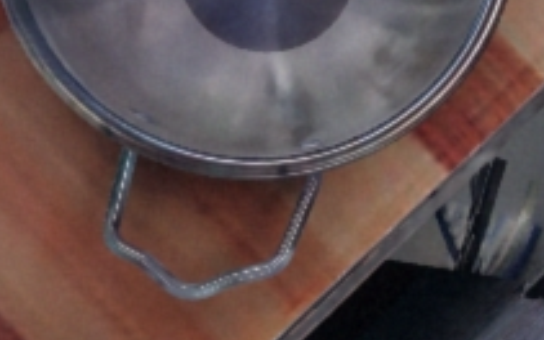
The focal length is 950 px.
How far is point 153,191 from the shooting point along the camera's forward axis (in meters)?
0.206

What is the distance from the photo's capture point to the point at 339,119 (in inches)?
7.56

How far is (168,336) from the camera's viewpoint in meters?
0.202

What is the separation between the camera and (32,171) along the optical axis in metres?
0.208

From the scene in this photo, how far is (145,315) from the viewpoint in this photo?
203 millimetres

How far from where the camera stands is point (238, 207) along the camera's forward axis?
20.4 cm

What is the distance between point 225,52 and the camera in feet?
0.679

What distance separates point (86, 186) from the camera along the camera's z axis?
0.679 ft

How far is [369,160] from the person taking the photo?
204 millimetres

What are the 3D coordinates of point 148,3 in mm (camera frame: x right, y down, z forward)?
(-26, -35, 208)
